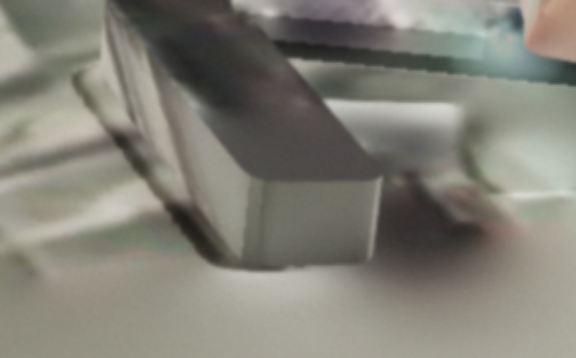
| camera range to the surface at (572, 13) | 510 mm |
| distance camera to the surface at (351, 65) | 543 mm |
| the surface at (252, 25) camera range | 535 mm |
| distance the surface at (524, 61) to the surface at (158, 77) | 56 mm |
